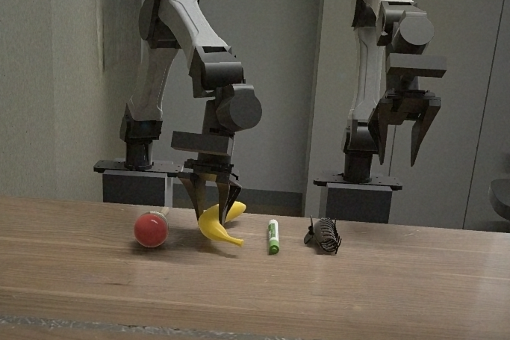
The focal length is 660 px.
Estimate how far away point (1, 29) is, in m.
1.912
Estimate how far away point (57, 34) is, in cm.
237.5
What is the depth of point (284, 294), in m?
0.952
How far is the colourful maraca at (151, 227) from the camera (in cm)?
106.3
